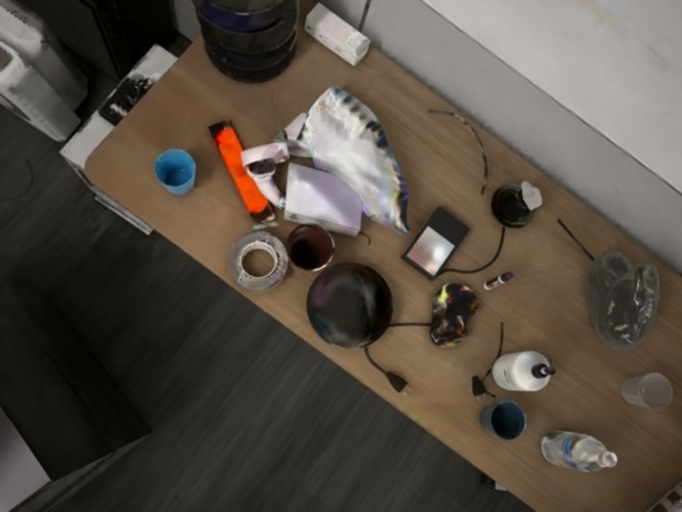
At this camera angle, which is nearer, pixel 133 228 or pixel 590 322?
pixel 590 322

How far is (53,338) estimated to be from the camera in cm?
154.9

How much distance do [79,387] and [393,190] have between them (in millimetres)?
845

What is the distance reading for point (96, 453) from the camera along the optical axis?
4.098ft

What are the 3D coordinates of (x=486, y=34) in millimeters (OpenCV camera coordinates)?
(276, -421, 1194)

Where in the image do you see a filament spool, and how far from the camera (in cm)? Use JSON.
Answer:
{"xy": [285, 27], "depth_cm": 123.8}

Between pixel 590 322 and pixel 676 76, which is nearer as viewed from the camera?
pixel 676 76

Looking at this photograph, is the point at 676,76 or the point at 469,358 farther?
the point at 469,358

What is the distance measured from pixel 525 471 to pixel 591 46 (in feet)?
2.67

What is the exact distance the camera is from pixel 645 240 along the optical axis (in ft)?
4.69

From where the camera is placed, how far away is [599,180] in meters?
1.35

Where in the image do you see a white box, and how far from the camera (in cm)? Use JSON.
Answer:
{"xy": [323, 207], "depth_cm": 124.8}

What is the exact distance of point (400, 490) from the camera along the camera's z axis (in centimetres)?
192.4

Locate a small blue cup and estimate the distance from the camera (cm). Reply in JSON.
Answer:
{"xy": [181, 163], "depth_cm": 126.3}

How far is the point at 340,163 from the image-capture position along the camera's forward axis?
125.5 cm

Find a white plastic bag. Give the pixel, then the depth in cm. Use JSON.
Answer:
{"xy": [366, 163], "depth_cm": 125.0}

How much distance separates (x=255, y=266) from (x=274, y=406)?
2.571 ft

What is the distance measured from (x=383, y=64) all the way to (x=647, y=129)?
56.8 centimetres

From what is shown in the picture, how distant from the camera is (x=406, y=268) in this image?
1.32 m

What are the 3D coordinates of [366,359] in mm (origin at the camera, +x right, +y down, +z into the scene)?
(51, 208, 1267)

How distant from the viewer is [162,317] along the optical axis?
193.0cm
